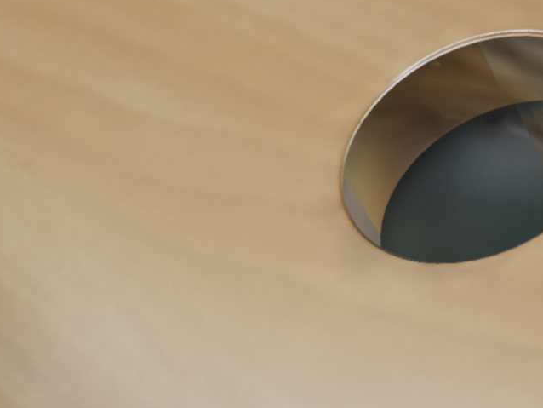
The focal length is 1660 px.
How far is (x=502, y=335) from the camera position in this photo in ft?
0.84

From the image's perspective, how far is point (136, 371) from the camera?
28.4 cm

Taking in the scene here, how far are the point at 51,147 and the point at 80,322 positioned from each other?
1.94 inches

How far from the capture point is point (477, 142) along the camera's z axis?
321mm

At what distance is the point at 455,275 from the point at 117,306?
0.06m

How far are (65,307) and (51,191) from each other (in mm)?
32

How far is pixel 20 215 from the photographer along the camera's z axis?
32.4 centimetres

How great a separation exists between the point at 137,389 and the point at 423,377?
53 millimetres

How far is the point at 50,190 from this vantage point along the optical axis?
32.5 cm

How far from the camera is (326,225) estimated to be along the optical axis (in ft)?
0.94

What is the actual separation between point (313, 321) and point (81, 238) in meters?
0.06

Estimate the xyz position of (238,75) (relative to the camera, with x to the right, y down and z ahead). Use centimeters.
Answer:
(-0.6, -2.5, 32.1)

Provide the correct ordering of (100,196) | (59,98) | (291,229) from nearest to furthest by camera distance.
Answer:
(291,229) < (100,196) < (59,98)

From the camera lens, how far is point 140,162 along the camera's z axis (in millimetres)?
318

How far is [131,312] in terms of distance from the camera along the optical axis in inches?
11.54

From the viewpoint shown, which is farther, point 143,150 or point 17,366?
point 143,150

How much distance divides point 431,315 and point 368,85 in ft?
0.19

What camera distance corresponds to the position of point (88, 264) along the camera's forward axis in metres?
0.31

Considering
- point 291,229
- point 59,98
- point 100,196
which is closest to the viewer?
point 291,229

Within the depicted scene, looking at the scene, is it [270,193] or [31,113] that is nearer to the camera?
[270,193]

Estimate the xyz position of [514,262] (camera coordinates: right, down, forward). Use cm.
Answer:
(3.8, 0.9, 26.3)

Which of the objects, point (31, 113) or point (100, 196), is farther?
point (31, 113)

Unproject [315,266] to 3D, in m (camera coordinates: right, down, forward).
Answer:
(0.007, 0.011, 0.281)
